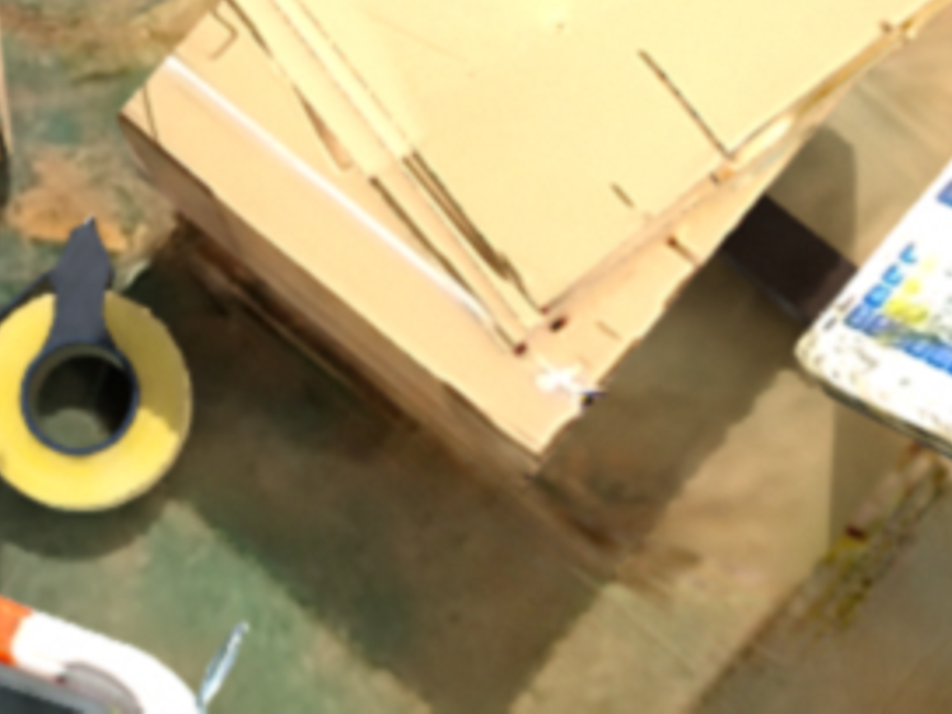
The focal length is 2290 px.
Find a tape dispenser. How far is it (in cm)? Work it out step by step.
Pixel: (159, 414)
Endpoints: (14, 299), (143, 493)
Apparent span = sqrt((143 - 14)^2 + (493 - 299)^2) = 233 px
Real span ≈ 15.7 cm
Depth = focal length * real span / apparent span = 2290 * 15.7 / 233 = 154.3 cm
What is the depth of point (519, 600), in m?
1.538
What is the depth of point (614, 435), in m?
1.572
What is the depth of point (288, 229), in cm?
135.4
